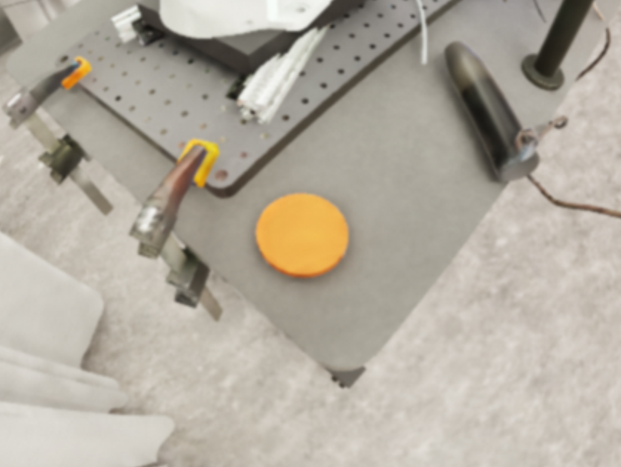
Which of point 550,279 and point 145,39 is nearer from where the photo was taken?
point 145,39

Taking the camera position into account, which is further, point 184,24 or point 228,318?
point 228,318

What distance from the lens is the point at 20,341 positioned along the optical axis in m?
0.856

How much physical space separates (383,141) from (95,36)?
35.7 cm

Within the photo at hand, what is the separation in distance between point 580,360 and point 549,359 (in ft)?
0.404

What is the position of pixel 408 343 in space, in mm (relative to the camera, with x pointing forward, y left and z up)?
(1176, -282, -310)

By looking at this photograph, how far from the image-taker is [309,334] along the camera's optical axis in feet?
0.967

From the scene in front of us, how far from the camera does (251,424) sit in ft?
3.539

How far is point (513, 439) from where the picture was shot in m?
1.039

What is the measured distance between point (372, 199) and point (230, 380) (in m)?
0.947

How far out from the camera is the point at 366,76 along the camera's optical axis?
0.399m

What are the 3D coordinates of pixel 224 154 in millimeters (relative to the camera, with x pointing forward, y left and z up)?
(342, 70, 65)

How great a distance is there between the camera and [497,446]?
103.3cm

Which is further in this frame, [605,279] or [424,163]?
[605,279]

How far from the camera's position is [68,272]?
1288 mm

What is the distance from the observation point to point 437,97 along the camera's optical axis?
0.388 meters

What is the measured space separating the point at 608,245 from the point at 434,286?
730mm
